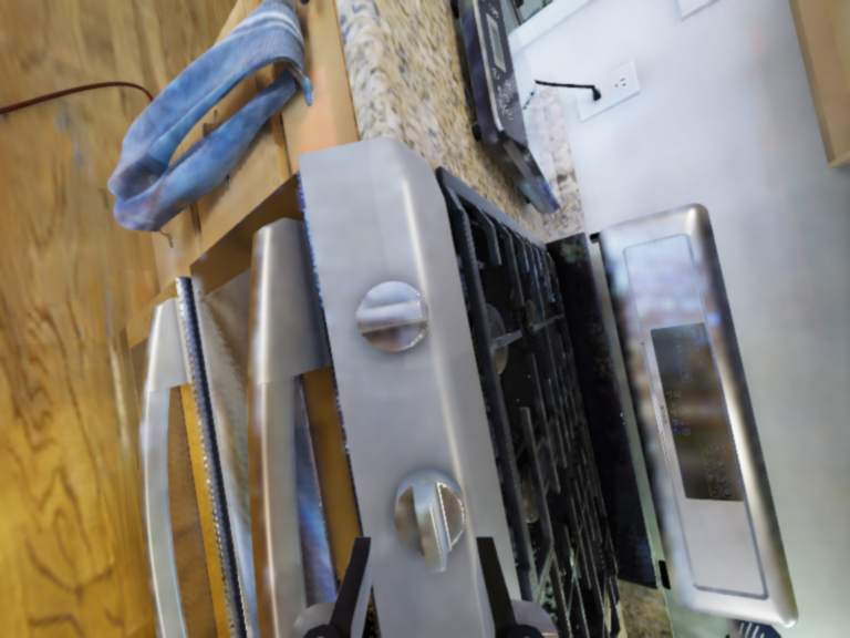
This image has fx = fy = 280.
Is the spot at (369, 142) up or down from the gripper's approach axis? up
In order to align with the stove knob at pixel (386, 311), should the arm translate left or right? left
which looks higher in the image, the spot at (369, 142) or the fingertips the spot at (369, 142)
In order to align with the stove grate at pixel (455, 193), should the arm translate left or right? right
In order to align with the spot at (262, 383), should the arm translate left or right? left
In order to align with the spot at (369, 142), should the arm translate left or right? left
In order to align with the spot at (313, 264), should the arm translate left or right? left
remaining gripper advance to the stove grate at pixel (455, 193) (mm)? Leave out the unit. 133
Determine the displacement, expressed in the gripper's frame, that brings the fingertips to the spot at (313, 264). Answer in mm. 86 left, 149 up, 93 forward
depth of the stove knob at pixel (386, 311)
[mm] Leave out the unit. 159
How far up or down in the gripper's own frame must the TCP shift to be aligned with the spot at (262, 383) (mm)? 63 up
